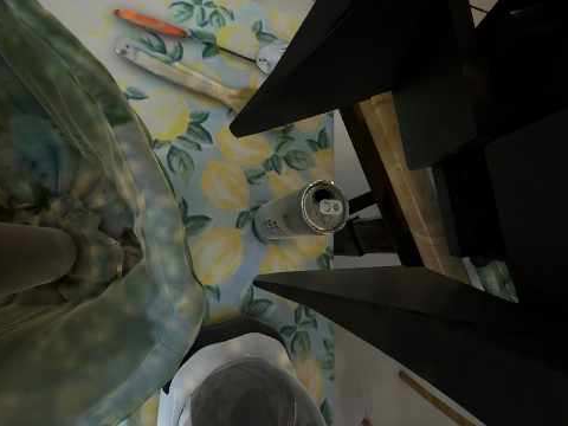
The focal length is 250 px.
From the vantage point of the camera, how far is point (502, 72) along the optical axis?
75 millimetres

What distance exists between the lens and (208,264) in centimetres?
34.2

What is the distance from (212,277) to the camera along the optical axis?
0.34 meters

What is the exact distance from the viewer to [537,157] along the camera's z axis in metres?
0.06

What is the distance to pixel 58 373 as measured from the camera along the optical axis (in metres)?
0.12

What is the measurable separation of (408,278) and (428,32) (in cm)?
8.3

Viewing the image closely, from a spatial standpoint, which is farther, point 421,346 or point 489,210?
point 489,210

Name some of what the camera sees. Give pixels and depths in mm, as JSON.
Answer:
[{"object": "metal slotted spatula", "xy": [272, 56], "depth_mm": 421}, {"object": "silver can", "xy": [318, 211], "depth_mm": 252}, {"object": "crumpled waste", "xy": [96, 245], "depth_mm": 252}, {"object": "wooden slotted utensil", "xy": [131, 47], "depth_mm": 319}]

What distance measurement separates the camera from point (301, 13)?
1.46 meters

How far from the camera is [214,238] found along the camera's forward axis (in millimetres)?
350

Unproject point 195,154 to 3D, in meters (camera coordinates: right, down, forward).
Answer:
(-0.136, -0.087, 0.354)

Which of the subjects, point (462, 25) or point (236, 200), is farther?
point (236, 200)

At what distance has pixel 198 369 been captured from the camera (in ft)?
0.89

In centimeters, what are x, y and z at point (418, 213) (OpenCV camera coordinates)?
(21.9, 0.2, 44.1)

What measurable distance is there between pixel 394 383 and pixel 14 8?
1.79 metres

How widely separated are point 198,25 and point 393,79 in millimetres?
408

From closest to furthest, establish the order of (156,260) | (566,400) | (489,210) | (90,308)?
(566,400) < (489,210) < (156,260) < (90,308)

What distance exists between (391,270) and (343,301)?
43 mm
